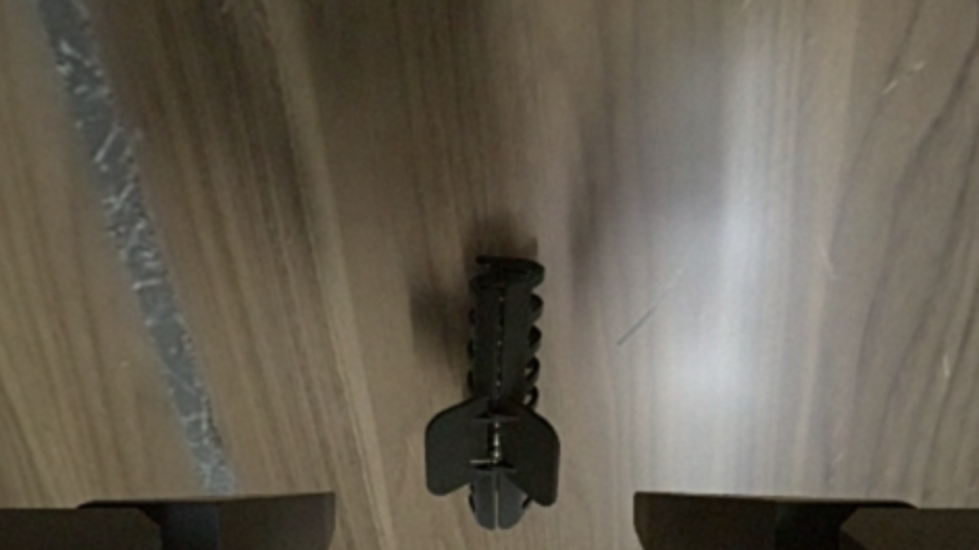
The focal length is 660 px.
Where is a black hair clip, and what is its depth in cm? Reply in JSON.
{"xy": [461, 438], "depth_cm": 22.2}
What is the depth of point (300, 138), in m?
0.238
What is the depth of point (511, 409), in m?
0.221
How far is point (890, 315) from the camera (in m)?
0.230
